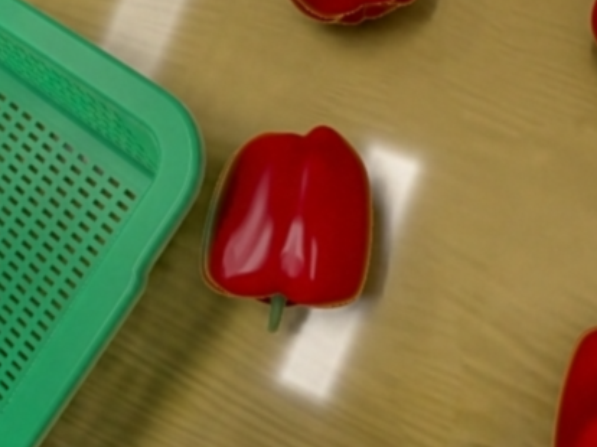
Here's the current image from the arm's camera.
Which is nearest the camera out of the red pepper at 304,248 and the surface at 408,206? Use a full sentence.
In the comparison between the red pepper at 304,248 and the surface at 408,206, the closer to the camera is the red pepper at 304,248.
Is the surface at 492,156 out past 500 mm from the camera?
No
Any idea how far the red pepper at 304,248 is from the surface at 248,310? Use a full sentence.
Measured point to point, the red pepper at 304,248 and the surface at 248,310 are 86 mm apart.
